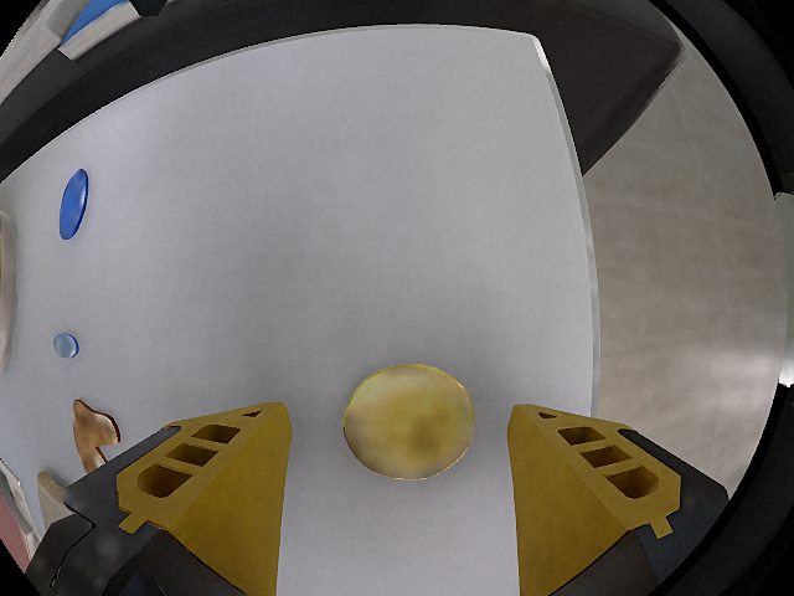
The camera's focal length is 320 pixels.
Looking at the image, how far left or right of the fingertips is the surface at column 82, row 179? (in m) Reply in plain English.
To be in line with the surface at column 82, row 179, the fingertips should slide 0.182 m to the left.
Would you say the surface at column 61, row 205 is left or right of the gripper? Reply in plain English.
Aligning the TCP with the surface at column 61, row 205 requires a shift to the left.
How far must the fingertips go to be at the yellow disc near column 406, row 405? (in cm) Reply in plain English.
Measured from the fingertips, the yellow disc near column 406, row 405 is 1.1 cm away.
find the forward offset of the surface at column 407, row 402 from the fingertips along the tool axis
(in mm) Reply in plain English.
The fingertips would draw level with the surface at column 407, row 402 after a forward move of 10 mm.
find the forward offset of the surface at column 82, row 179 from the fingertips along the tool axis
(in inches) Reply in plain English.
Counting only the direction the gripper points, the surface at column 82, row 179 is ahead of the jaw tips by 2.3 in.
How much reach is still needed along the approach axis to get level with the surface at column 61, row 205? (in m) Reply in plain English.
Along the tool axis, the surface at column 61, row 205 sits beyond the tool tip by 0.052 m.
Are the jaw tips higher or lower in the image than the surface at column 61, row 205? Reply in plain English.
In the image, the jaw tips appear lower than the surface at column 61, row 205.
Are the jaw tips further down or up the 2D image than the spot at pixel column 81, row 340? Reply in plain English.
In the 2D image, the jaw tips appear further down.
